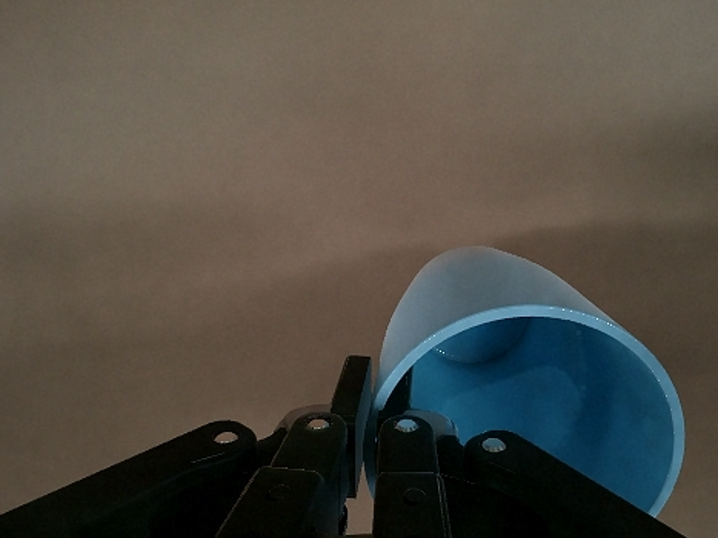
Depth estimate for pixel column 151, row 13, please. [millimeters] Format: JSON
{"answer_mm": 255}

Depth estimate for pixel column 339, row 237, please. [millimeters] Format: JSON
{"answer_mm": 273}

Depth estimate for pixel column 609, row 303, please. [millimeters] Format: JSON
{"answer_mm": 270}

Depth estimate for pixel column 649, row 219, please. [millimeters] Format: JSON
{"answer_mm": 259}

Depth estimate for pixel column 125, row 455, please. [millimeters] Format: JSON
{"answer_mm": 311}

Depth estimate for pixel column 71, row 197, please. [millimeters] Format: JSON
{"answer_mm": 278}

